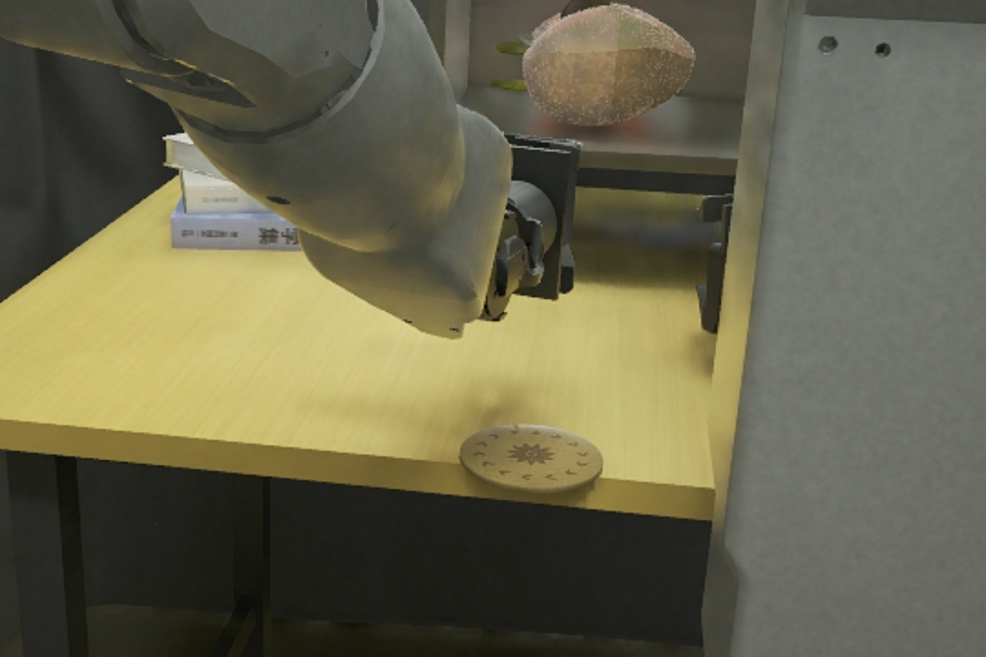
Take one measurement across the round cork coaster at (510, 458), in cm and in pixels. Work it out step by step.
Actual span ≈ 9.6 cm
Edges: (460, 458), (602, 458)
Span in the image = 602 - 460 = 142 px
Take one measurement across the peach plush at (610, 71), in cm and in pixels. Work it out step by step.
Actual span ≈ 15.1 cm
Edges: (533, 32), (668, 100)
Span in the image = √((668 - 533)² + (100 - 32)²) = 151 px
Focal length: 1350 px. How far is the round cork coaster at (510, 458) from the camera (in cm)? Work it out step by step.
Depth = focal length · actual span / span in the image = 1350 · 9.6 / 142 = 91.3 cm
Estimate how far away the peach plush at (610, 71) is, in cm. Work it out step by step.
Depth = focal length · actual span / span in the image = 1350 · 15.1 / 151 = 135.0 cm
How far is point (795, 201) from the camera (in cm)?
59.7
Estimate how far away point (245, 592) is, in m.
1.791
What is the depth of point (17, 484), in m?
1.054
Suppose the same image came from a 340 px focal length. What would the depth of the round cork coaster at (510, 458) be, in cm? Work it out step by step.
Depth = focal length · actual span / span in the image = 340 · 9.6 / 142 = 23.0 cm
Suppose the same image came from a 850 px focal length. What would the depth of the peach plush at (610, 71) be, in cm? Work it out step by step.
Depth = focal length · actual span / span in the image = 850 · 15.1 / 151 = 85.0 cm
